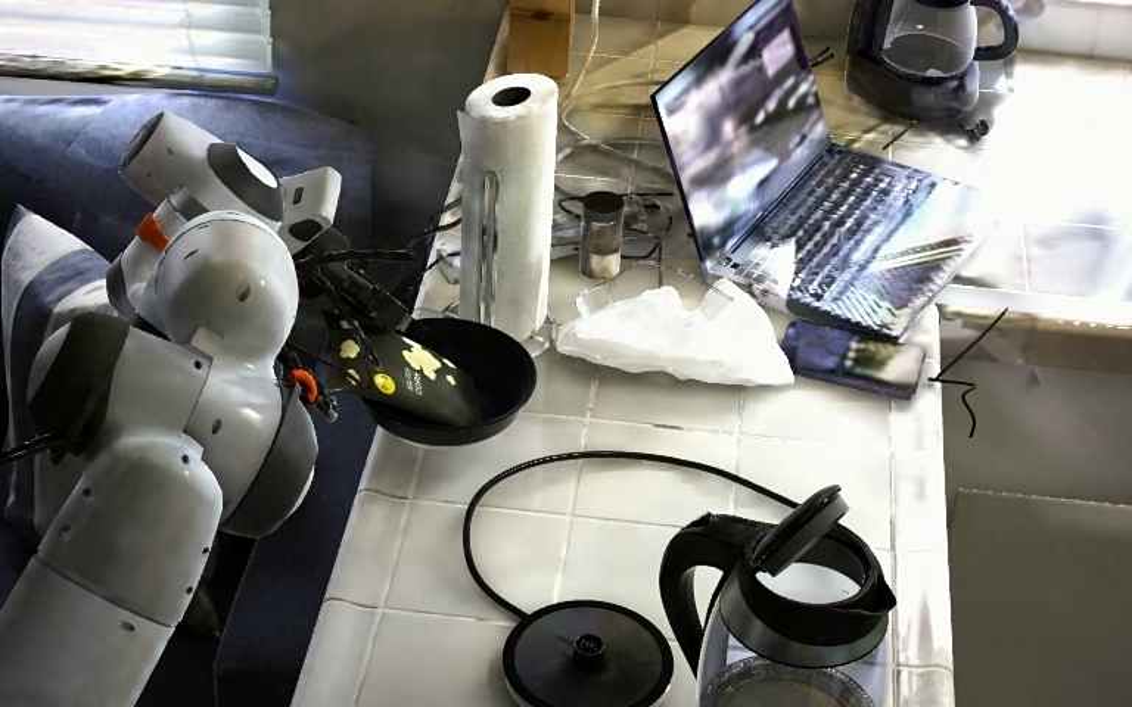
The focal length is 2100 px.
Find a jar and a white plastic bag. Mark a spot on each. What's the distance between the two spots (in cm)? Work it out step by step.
Jar: at (599, 227), depth ≈ 228.7 cm
White plastic bag: at (687, 343), depth ≈ 216.5 cm
Gap in the image plane ≈ 15.6 cm
Depth gap = 228.7 − 216.5 = 12.2 cm
Distance = √(gap in the image plane² + depth gap²) = √(15.6² + 12.2²) = 19.8 cm
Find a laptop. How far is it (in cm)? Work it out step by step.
Pixel: (765, 186)
Edges: (675, 72), (929, 306)
Size in the image = √((929 − 675)² + (306 − 72)²) = 345 px
Actual size ≈ 37.7 cm
Depth = focal length × actual size ÷ size in the image = 2100 × 37.7 ÷ 345 = 229.5 cm
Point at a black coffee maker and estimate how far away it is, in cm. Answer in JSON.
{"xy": [888, 95], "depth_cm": 264.1}
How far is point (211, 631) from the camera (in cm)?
257.2
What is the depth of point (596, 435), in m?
2.11
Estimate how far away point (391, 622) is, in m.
1.89
